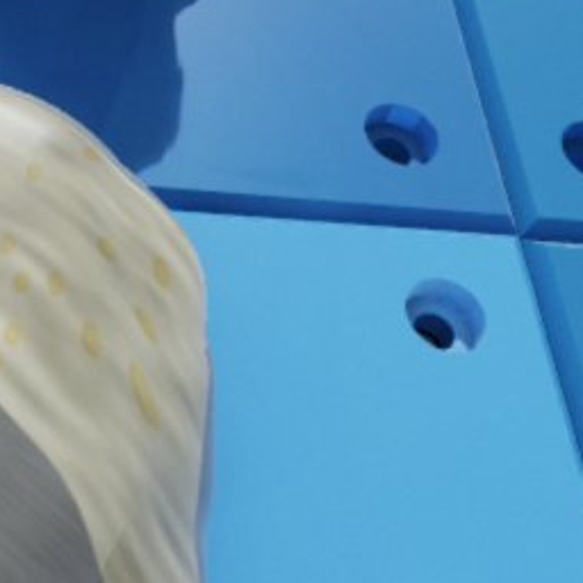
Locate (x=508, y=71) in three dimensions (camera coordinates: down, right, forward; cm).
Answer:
(-12.0, 11.7, 82.6)

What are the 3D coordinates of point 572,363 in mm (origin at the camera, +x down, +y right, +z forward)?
(33, 131, 731)

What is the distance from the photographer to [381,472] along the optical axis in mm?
661

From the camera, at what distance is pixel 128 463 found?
49.0 cm

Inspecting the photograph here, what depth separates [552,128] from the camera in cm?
81.2

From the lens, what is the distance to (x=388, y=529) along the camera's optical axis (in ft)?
2.121

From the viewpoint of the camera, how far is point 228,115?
0.746 meters

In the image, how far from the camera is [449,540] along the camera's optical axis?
0.653 m

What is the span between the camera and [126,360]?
20.17 inches

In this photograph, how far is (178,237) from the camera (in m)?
0.579

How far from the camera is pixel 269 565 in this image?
0.619m
